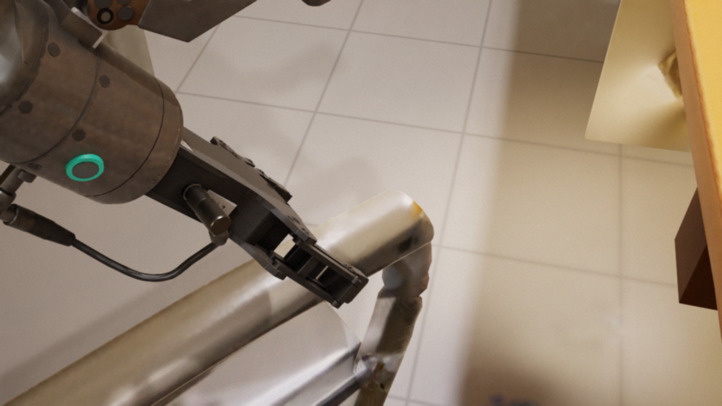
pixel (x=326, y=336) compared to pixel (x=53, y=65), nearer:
Pixel (x=53, y=65).
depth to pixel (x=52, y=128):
26.8 cm.
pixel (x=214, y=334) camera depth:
42.2 cm.
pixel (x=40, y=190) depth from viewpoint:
78.8 cm.
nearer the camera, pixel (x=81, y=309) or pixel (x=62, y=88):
Pixel (x=62, y=88).
